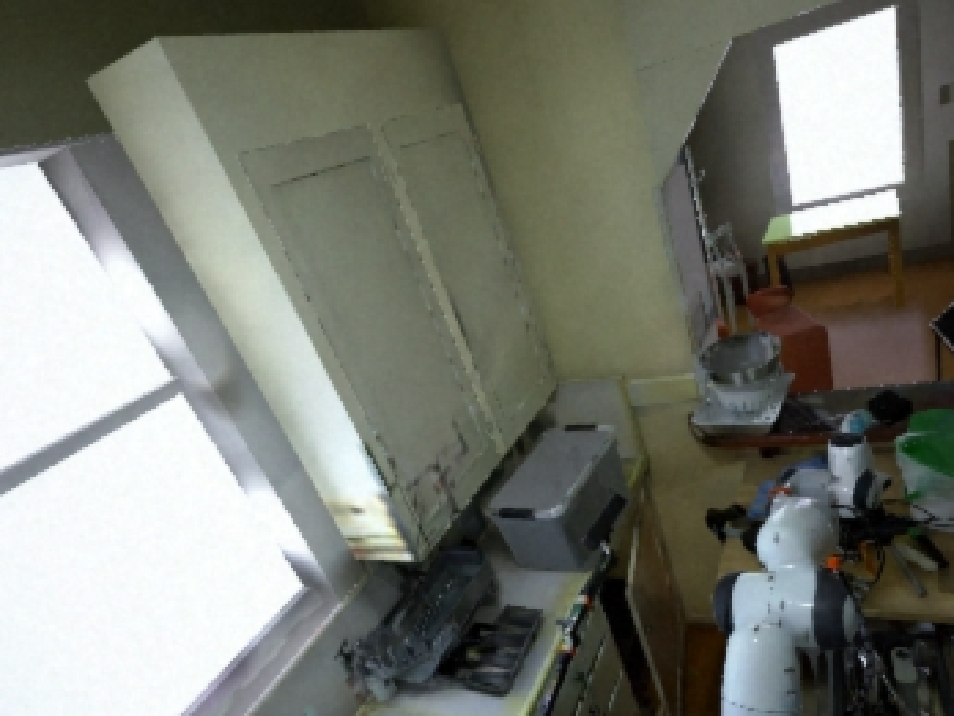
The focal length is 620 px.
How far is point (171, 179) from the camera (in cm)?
119.8
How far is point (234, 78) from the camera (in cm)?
117.3
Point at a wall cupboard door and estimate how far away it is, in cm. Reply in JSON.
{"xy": [308, 187], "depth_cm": 131.8}
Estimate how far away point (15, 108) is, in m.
1.059
